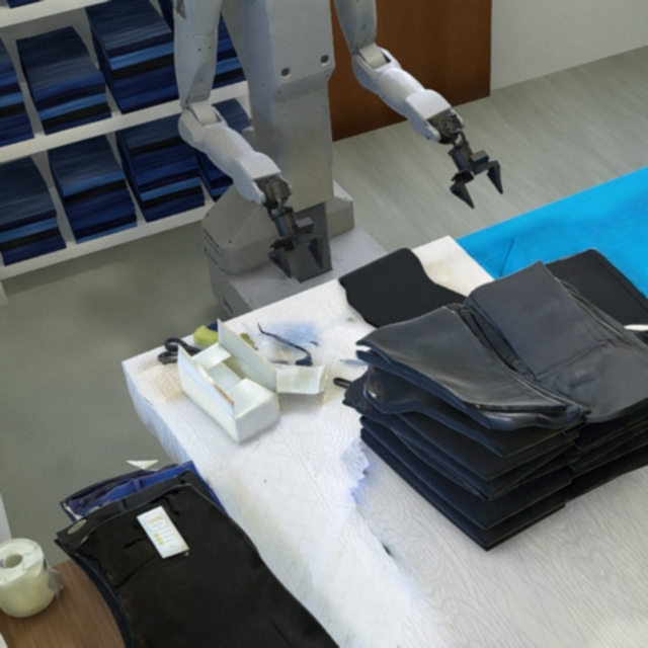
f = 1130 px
measured depth of the open white cardboard box at (234, 411): 7.6 feet
measured depth of the spot at pixel (623, 405): 6.3 feet
depth reading for the spot at pixel (387, 98): 10.5 feet
depth to the spot at pixel (264, 217): 11.8 feet
the spot at pixel (412, 92) camera range: 10.3 feet
